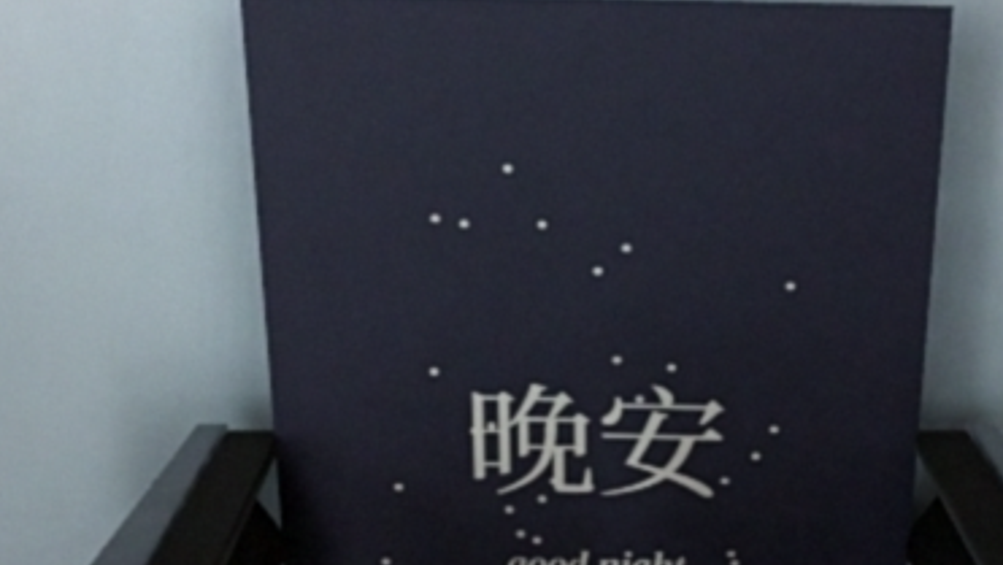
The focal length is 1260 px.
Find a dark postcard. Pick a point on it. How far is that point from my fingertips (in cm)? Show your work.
Where the fingertips would meet: at (593, 432), depth ≈ 20.3 cm
Dark postcard: at (679, 352), depth ≈ 17.8 cm
Forward = object depth − fingertip depth = 17.8 − 20.3 = -2.5 cm
Right of the fingertips ≈ 1.2 cm
Down from the fingertips ≈ -1.6 cm
Distance = √(forward² + right² + down²) = √((-2.5)² + 1.2² + (-1.6)²) = 3.2 cm
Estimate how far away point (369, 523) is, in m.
0.185
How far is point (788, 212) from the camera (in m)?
0.172
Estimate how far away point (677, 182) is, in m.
0.171
